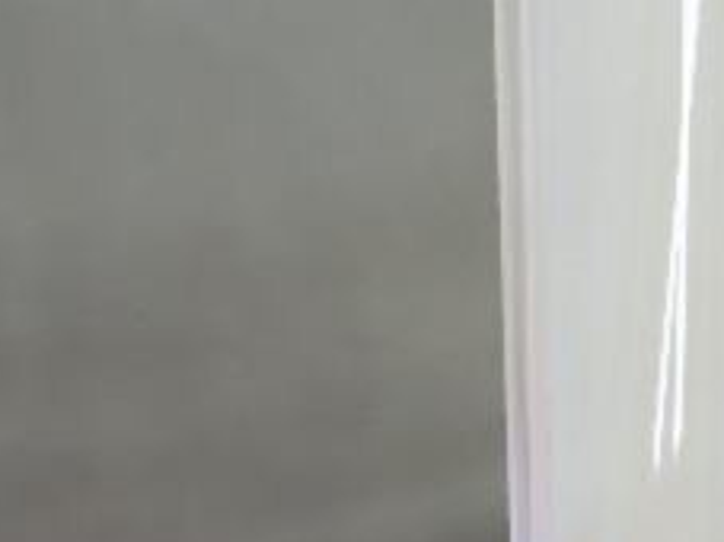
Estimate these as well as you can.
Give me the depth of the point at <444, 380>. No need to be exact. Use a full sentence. Measured from the camera, the point at <444, 380> is 9cm away.
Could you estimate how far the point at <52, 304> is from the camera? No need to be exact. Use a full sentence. Relative to the camera, the point at <52, 304> sits at a depth of 9cm.
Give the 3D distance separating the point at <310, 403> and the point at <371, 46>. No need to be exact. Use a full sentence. In the real scene, the point at <310, 403> and the point at <371, 46> are separated by 2cm, point to point.
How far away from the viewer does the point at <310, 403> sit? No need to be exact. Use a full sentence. The point at <310, 403> appears at a camera distance of 9cm.
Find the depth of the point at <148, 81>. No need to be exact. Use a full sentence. The point at <148, 81> is at a depth of 8cm.
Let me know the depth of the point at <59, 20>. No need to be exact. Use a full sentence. Seen from the camera, the point at <59, 20> lies at a depth of 8cm.
